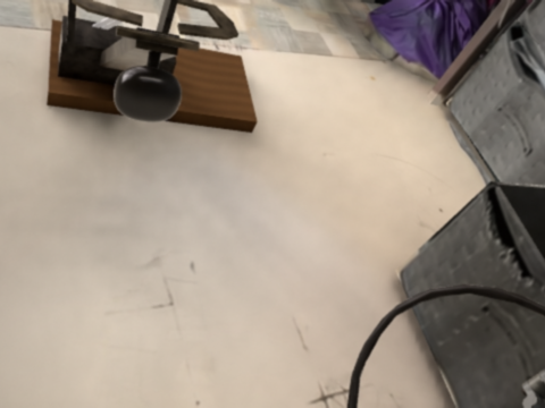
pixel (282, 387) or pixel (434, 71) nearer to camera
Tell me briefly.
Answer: It looks like pixel (282, 387) is nearer.
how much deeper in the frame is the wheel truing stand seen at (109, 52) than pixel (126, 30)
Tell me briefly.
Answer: 16.1 centimetres more distance.
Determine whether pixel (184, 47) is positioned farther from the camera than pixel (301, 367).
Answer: No.
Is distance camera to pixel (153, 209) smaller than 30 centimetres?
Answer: No.
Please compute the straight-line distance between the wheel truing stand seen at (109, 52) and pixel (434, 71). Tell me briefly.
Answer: I'd say 66.9 centimetres.
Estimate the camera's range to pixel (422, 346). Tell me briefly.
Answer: 66.3 centimetres.
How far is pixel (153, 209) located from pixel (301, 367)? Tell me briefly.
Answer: The distance is about 24.3 centimetres.
